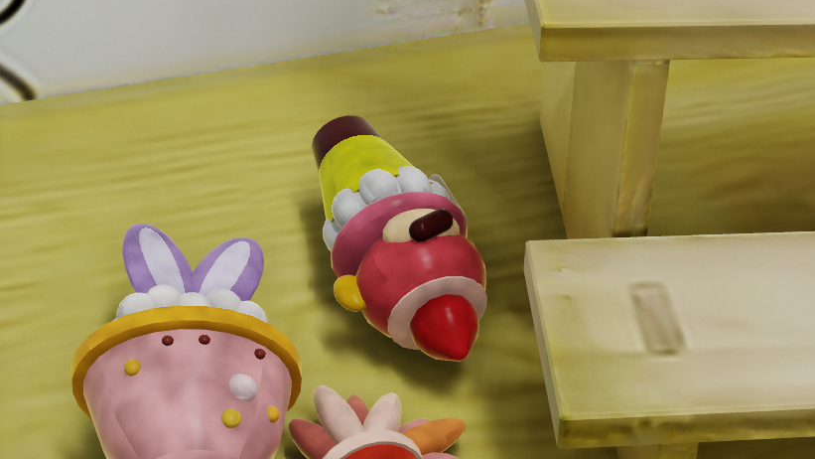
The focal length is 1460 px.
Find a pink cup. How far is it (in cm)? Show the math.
Pixel: (151, 371)
Edges: (73, 357), (298, 357)
Size in the image = 298 − 73 = 225 px
True size ≈ 5.2 cm
Distance from the camera = focal length × true size ÷ size in the image = 1460 × 5.2 ÷ 225 = 33.7 cm
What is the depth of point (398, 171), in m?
0.400
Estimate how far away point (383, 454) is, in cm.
32.8
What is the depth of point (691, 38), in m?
0.331
